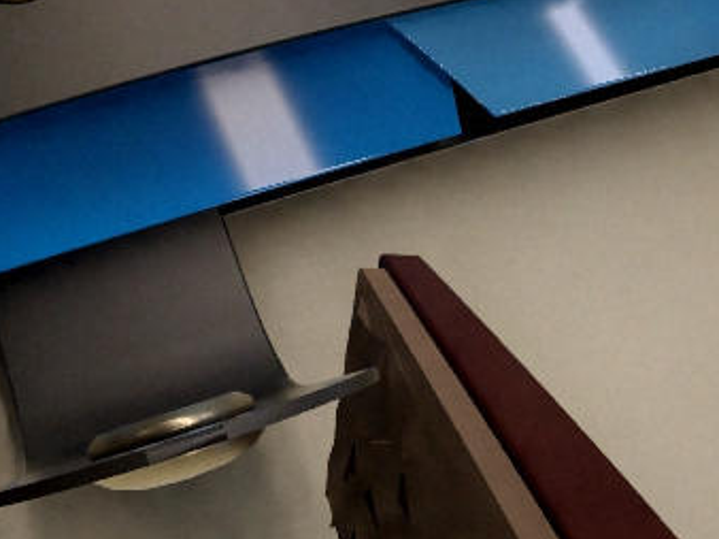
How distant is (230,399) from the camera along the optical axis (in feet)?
0.152

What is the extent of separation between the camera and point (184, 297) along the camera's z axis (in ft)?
0.272

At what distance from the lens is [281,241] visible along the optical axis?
0.098 metres

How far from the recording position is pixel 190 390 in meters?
0.078

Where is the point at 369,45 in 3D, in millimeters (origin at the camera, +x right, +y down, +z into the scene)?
(2, -25, 92)

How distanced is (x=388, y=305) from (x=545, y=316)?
0.049 meters

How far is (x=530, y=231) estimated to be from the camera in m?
0.107

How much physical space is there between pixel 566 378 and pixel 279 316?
36mm

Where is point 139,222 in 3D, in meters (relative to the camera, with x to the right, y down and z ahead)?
(-0.022, -0.005, 0.079)

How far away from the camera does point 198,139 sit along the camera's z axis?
84 mm

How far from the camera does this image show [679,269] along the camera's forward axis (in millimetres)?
111

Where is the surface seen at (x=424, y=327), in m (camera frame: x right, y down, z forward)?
(0.004, 0.004, 0.056)

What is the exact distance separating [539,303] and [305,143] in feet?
0.123

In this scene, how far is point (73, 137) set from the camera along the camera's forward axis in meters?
0.081

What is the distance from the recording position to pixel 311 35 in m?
0.088
